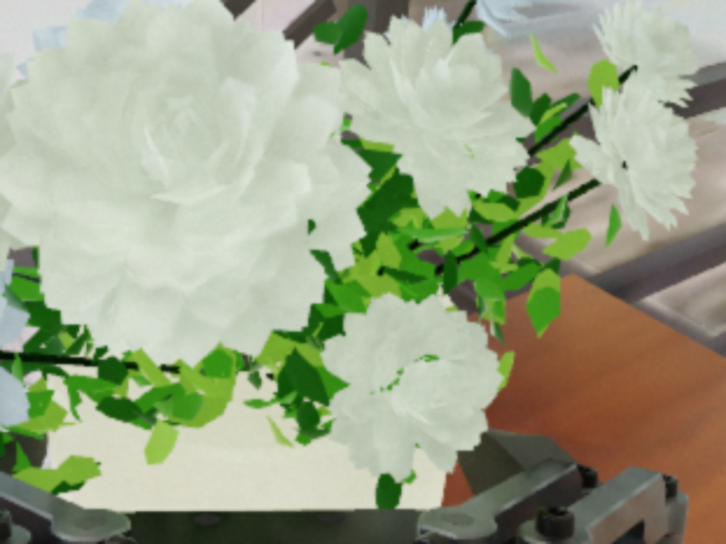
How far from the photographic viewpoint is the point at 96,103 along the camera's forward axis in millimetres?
120

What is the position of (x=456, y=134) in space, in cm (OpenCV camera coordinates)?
(1.7, -2.5, 16.8)

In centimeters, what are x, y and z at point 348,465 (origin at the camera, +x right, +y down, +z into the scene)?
(-0.3, 4.0, 18.1)

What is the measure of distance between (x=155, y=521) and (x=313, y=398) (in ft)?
0.131

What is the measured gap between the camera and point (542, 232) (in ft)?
0.681

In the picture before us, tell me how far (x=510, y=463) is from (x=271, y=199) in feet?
0.283

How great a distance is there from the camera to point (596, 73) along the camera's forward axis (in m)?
0.204

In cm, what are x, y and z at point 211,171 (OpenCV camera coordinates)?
(-2.1, -1.4, 12.5)

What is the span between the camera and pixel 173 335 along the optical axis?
0.430 ft

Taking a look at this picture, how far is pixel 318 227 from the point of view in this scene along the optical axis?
0.137 metres

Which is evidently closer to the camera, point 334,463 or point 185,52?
point 185,52

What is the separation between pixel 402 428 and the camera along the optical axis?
0.165 meters

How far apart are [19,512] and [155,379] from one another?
0.049m

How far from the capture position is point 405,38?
0.559ft

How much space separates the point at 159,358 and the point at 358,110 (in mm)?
66

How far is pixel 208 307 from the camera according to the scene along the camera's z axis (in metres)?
0.123

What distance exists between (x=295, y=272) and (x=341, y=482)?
6.6 cm

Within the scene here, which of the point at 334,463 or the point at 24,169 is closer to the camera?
the point at 24,169

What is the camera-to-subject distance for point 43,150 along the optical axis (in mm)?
132

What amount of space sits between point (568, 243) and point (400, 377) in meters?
0.056
